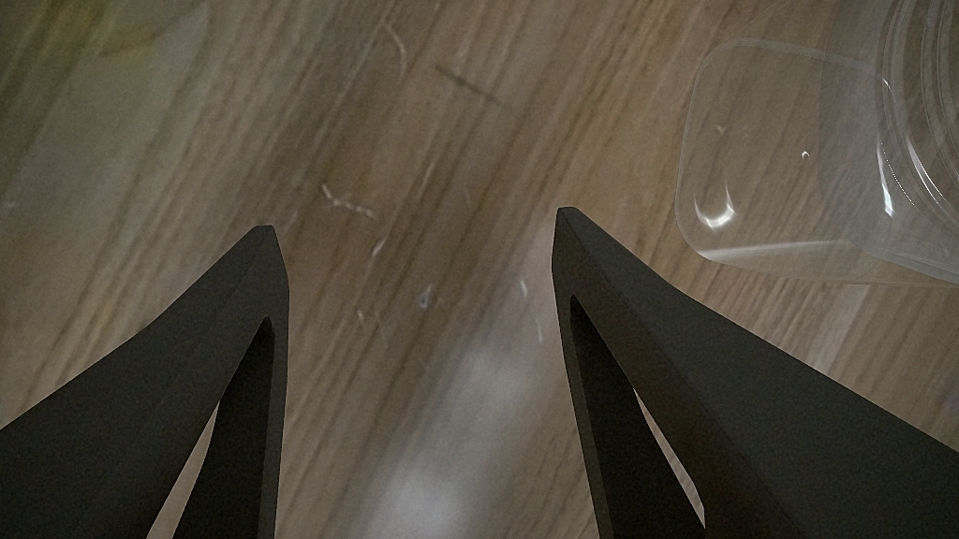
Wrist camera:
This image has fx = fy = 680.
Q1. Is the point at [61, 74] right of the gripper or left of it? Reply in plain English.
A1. Easy: left.

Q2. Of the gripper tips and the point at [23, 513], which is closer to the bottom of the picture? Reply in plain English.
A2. The point at [23, 513] is nearer the bottom of the picture than the gripper tips.

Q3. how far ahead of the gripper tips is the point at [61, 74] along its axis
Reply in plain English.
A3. 0.136 meters ahead.

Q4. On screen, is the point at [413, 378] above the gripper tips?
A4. No.

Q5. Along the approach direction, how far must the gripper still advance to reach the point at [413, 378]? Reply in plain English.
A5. The point at [413, 378] is 0.059 meters ahead.

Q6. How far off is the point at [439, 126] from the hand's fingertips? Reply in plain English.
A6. Around 0.136 meters, I'd say.

